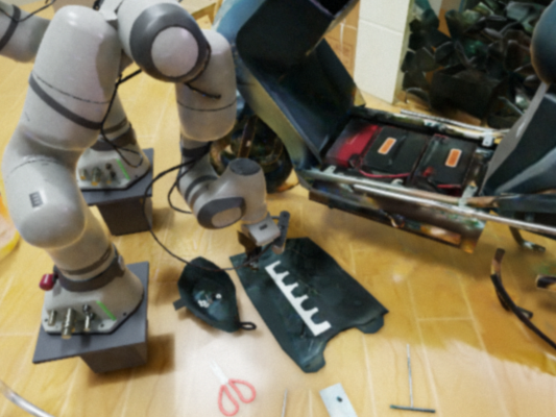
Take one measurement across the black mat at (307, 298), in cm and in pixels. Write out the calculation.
Real size ≈ 28.8 cm
Endpoints: (267, 327), (347, 272)
Apparent size = √((347 - 267)² + (327 - 272)²) = 97 px
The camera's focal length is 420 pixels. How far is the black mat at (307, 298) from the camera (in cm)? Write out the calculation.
Distance from the camera = focal length × real size / apparent size = 420 × 28.8 / 97 = 124.7 cm
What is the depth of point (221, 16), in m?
0.920
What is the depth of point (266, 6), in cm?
82.4
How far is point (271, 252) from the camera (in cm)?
129.6
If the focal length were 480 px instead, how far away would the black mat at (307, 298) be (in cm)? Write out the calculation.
Distance from the camera = focal length × real size / apparent size = 480 × 28.8 / 97 = 142.5 cm
